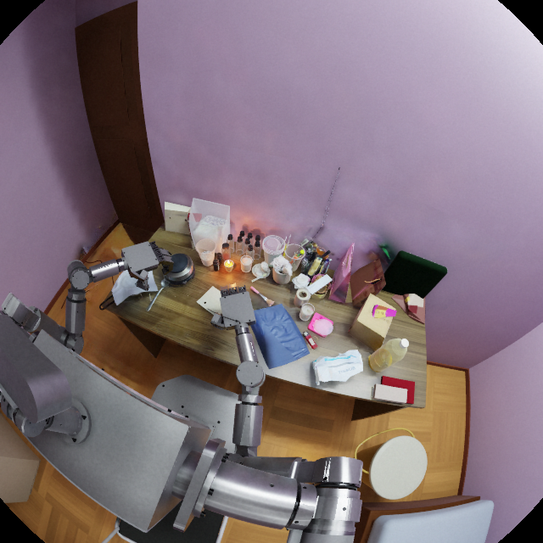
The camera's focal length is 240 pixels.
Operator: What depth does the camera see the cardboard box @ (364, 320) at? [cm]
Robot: 87.0
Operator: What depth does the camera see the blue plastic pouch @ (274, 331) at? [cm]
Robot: 92.8
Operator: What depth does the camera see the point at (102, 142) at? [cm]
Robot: 150.1
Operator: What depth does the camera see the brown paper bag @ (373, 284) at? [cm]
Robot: 99.4
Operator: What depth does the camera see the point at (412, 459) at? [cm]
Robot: 85.8
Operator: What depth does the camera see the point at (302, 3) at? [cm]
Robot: 38.0
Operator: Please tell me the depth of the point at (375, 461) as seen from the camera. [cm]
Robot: 87.3
